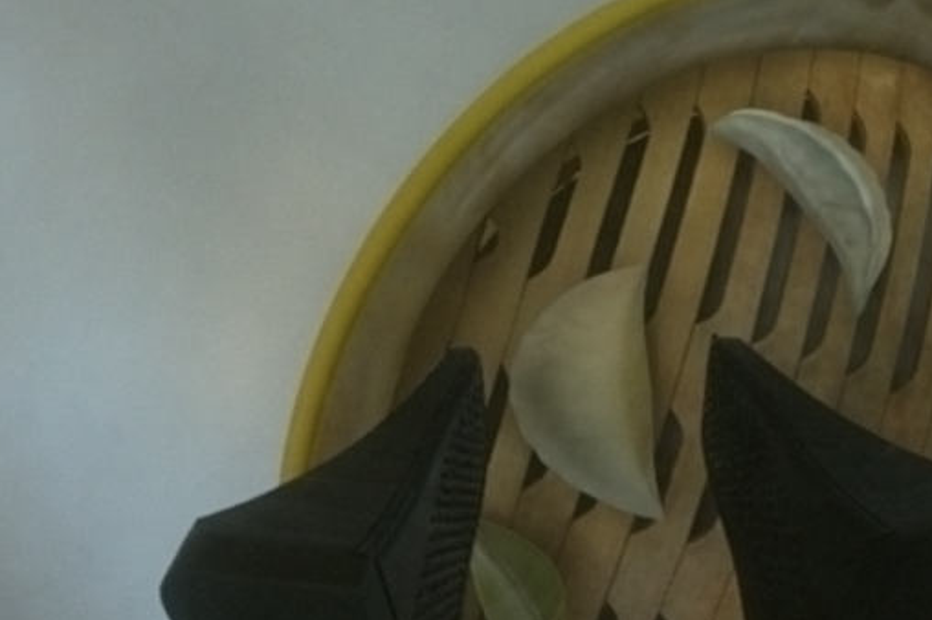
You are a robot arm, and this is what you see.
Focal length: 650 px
How long is the cream-colored dumpling near (597, 325) in reality? Use a full sentence. The longest side of the cream-colored dumpling near (597, 325) is approximately 0.048 m.
